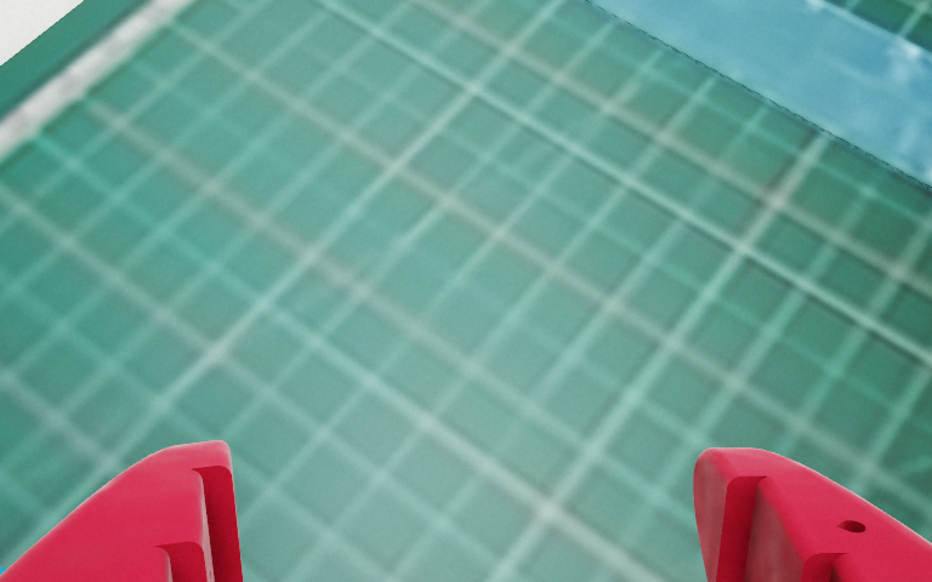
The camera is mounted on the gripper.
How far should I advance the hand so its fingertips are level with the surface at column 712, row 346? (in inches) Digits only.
2.4

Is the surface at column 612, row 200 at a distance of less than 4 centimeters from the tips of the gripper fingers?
no

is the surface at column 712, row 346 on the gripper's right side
yes

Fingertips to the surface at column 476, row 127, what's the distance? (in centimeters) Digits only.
9.0

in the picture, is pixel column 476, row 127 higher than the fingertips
yes

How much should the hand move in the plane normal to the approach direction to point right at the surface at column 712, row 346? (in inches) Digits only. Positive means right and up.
(1.3, -0.7)

